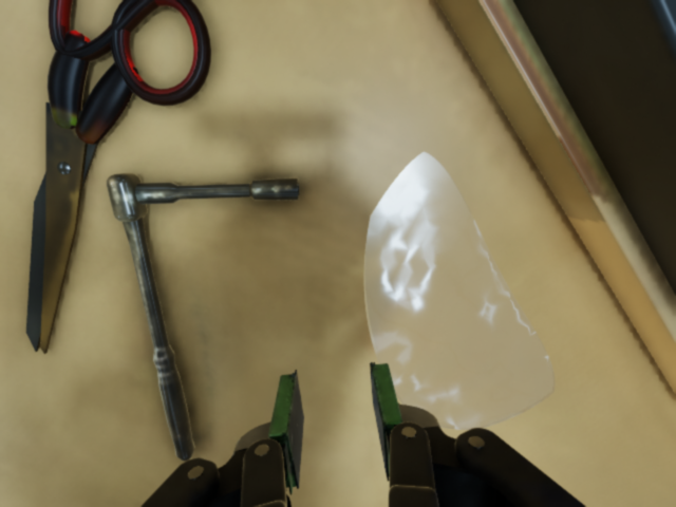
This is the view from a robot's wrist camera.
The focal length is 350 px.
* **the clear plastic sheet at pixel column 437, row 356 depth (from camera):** 9.1 inches
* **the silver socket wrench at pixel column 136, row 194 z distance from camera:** 7.7 inches
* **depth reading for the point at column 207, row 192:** 7.8 inches
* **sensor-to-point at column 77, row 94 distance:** 7.4 inches
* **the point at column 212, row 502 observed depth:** 3.9 inches
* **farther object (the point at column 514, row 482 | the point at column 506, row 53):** the point at column 506, row 53
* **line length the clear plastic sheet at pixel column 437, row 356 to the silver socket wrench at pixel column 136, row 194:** 8.3 inches
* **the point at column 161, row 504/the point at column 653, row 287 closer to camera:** the point at column 161, row 504
